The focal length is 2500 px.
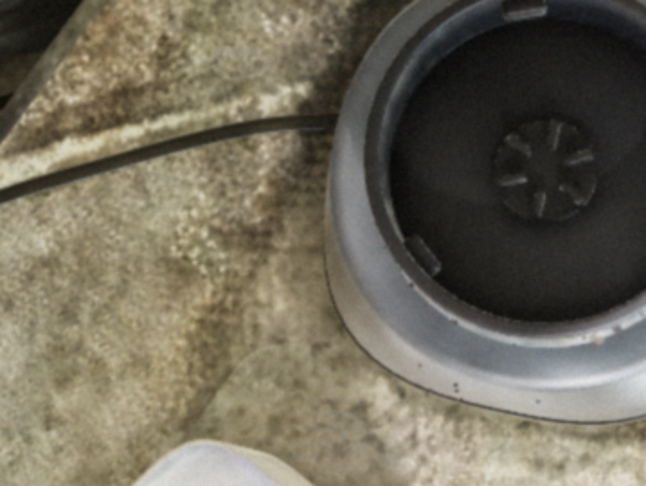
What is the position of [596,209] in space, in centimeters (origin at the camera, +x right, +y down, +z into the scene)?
(9.0, -1.1, 82.5)

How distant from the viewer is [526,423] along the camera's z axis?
2.959ft

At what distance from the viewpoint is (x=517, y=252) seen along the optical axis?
0.826 meters

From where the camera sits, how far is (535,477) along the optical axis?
899 mm

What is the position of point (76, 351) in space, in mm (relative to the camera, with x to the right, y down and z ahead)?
(-91, 40, 921)

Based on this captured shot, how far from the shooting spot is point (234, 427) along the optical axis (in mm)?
912

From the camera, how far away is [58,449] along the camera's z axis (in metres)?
0.918

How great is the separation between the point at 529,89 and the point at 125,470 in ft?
0.695

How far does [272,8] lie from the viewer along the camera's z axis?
0.928m

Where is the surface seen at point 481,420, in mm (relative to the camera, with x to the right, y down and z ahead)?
(57, 64, 904)

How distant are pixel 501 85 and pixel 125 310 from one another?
6.95 inches

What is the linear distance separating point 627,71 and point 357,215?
0.102 meters

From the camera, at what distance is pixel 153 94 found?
3.048 ft

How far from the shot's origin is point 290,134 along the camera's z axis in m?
0.922

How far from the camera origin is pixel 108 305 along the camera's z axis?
0.922 metres
